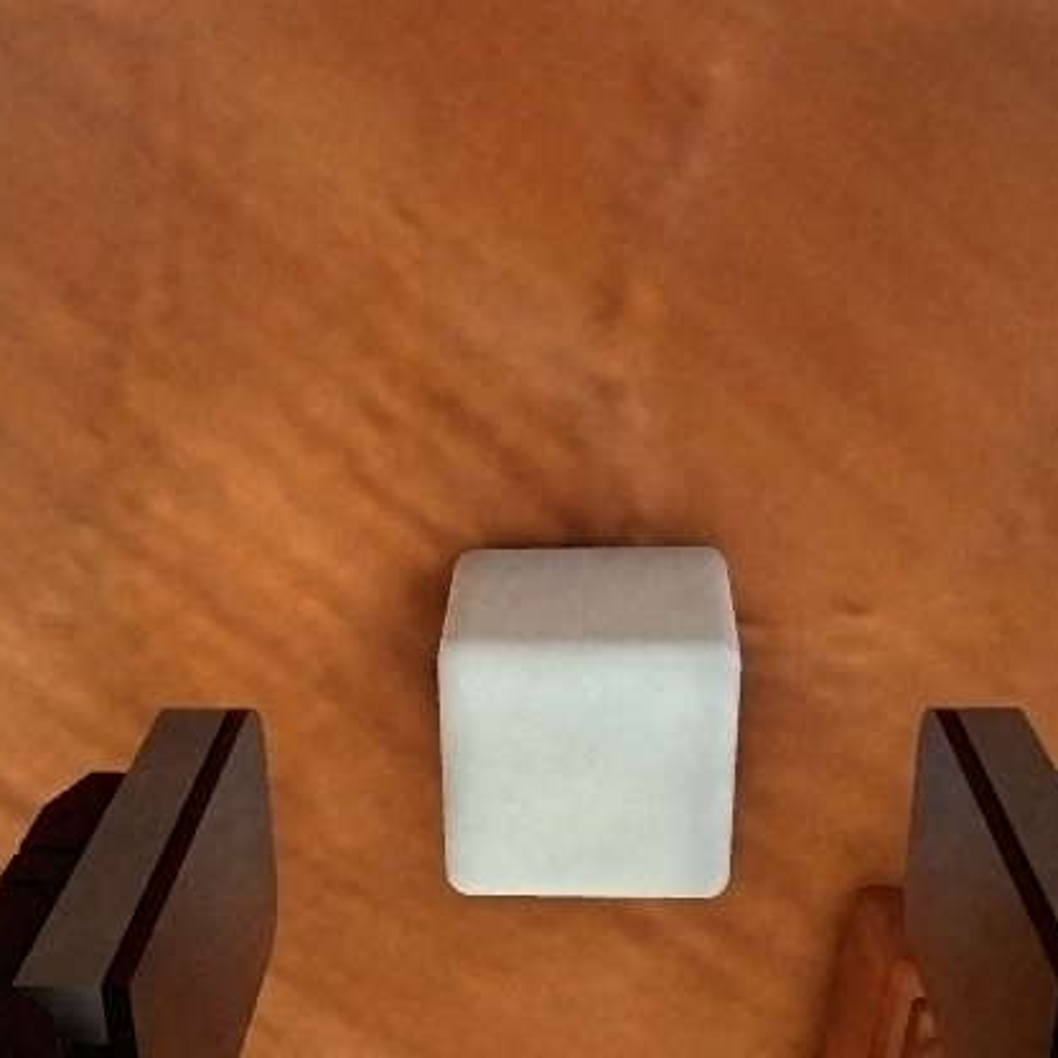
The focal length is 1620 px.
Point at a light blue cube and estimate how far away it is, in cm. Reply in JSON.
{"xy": [621, 657], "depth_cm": 13.0}
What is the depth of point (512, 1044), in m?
0.175
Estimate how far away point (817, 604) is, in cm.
15.2
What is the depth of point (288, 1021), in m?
0.175
